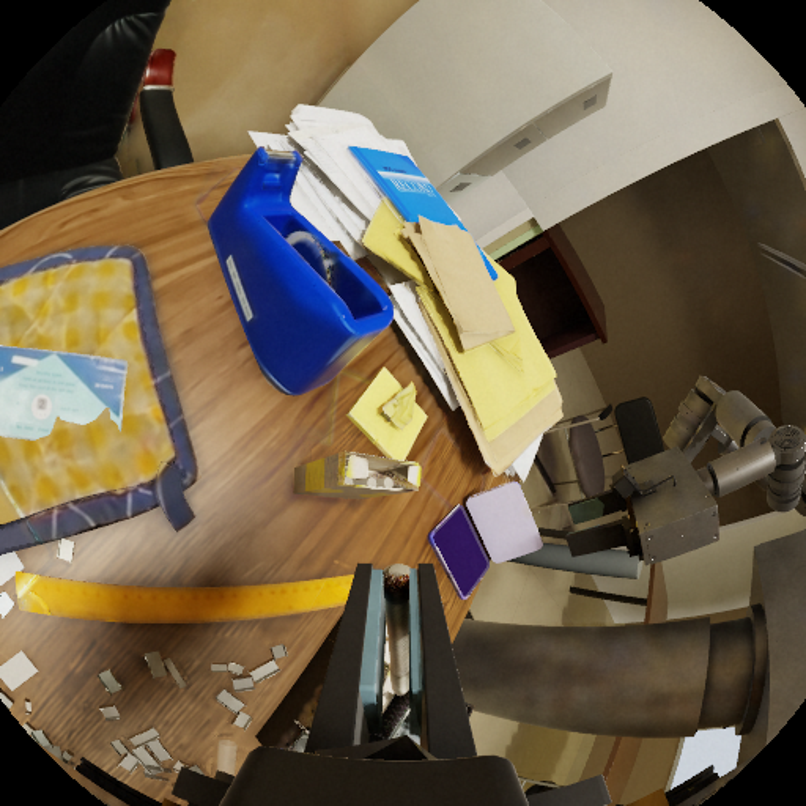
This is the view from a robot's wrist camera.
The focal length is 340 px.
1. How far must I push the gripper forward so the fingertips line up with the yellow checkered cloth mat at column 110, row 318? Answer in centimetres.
12.1 centimetres
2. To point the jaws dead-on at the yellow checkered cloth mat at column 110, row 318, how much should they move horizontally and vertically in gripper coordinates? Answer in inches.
left by 8.3 inches; up by 3.6 inches
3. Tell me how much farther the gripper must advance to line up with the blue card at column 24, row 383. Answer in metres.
0.054 metres
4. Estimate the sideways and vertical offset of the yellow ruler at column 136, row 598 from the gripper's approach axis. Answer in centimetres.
left by 17.3 centimetres; down by 8.3 centimetres
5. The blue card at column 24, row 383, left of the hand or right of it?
left
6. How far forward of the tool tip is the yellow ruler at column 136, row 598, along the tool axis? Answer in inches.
1.6 inches
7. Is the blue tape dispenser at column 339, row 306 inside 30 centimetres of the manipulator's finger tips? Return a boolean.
true
